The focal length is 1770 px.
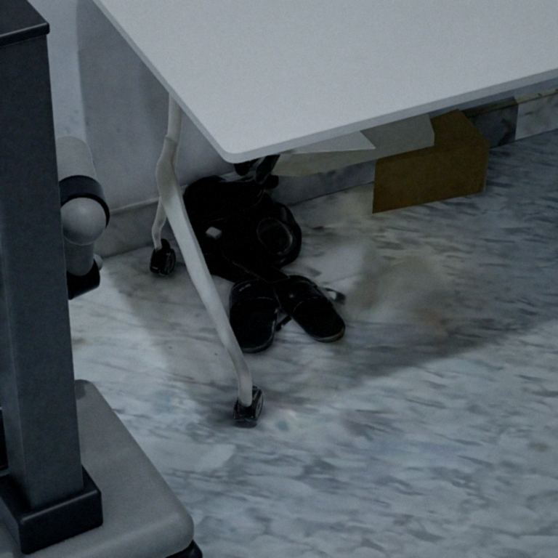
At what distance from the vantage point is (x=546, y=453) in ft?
11.874

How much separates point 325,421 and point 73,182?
0.976 m

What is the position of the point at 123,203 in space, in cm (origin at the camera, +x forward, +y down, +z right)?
(408.0, -17.5, -35.7)

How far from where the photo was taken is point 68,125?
12.756 feet

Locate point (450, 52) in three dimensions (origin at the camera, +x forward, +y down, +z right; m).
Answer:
(3.407, -0.435, 0.329)

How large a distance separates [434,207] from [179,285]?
680 millimetres

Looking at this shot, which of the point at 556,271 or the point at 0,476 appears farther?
the point at 556,271

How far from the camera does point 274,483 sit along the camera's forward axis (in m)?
3.544

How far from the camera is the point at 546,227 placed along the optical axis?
4.229 meters

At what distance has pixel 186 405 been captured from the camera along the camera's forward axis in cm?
372.3

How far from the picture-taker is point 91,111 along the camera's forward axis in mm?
3895

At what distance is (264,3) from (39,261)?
992 mm

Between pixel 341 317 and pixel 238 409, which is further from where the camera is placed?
pixel 341 317

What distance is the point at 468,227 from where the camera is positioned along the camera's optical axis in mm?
4226

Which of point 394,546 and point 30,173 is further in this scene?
point 394,546

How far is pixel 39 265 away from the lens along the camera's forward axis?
9.129 ft

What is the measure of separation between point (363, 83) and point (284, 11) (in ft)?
1.004

